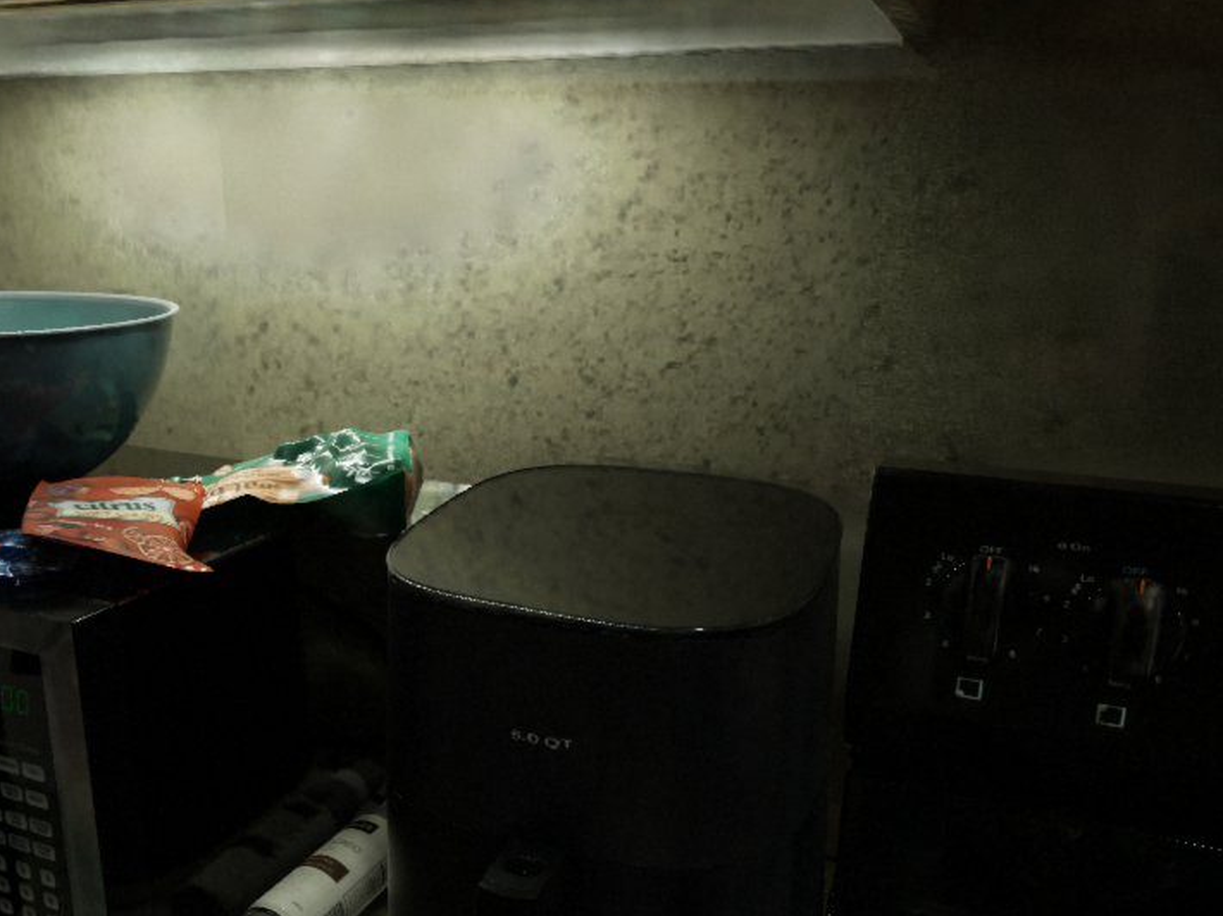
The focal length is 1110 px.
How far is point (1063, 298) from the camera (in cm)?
69.0
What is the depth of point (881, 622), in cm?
65.3
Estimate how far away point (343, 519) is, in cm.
73.8
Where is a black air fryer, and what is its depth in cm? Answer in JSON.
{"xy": [703, 605], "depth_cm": 57.3}
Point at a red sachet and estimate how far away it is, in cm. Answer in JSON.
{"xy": [123, 524], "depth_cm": 64.1}
